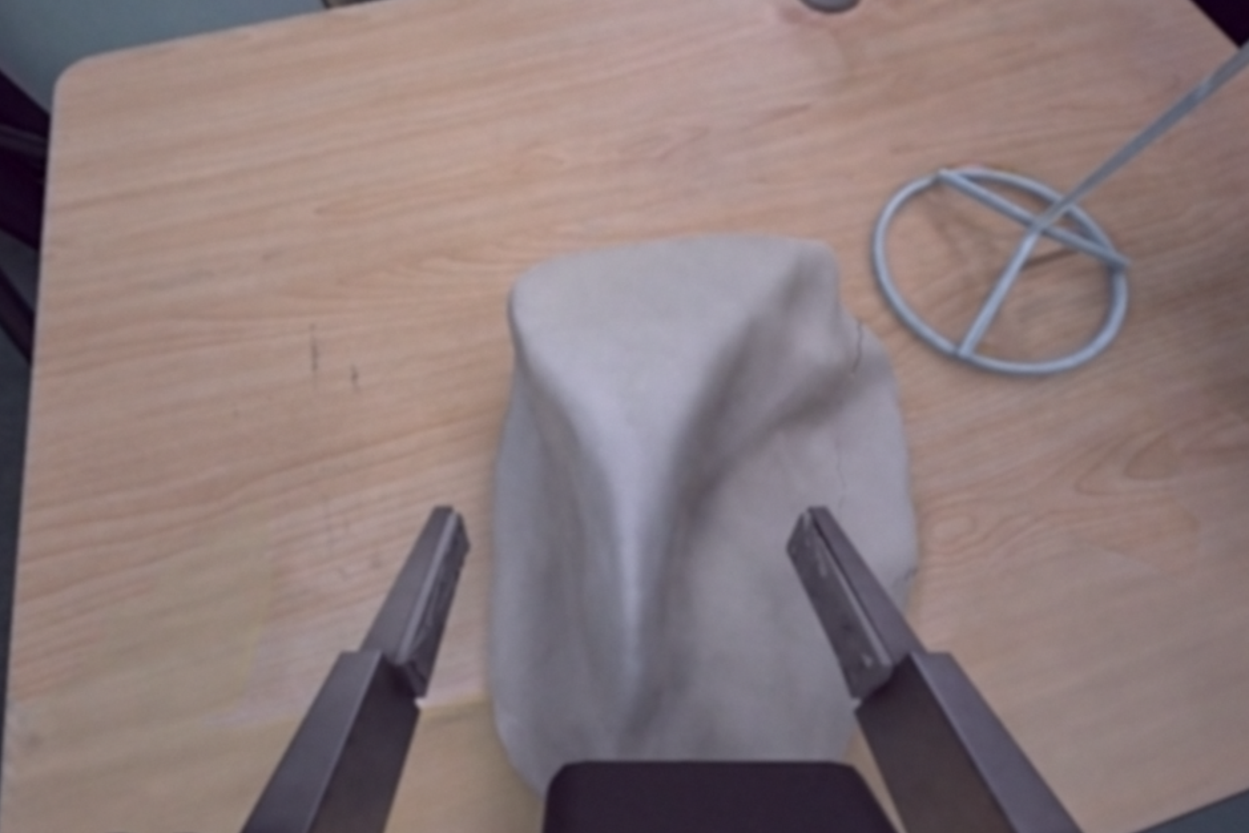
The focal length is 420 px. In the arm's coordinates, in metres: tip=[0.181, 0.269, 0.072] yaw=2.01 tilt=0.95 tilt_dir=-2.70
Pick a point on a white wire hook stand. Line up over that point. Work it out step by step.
White wire hook stand: at (1096, 236)
Spot straight below the gripper: (615, 552)
Error right in the image ≈ 0.284 m
Error up in the image ≈ 0.181 m
Image right, in the arm's axes = (cos(yaw), sin(yaw)) = (cos(2.01), sin(2.01)) = (-0.425, 0.905)
Image up, in the arm's axes = (-sin(yaw), cos(yaw)) = (-0.905, -0.425)
Move = error right · image right + error up · image up = 0.284 · (-0.425, 0.905) + 0.181 · (-0.905, -0.425) = (-0.285, 0.180) m
Target = tip + move = (0.181, 0.269) + (-0.285, 0.180) = (-0.104, 0.449) m
Length of the move = √((-0.285)² + 0.180²) = 0.337 m
Lined up to begin with (within 0.02 m)? 0.337 ≥ 0.02, so no
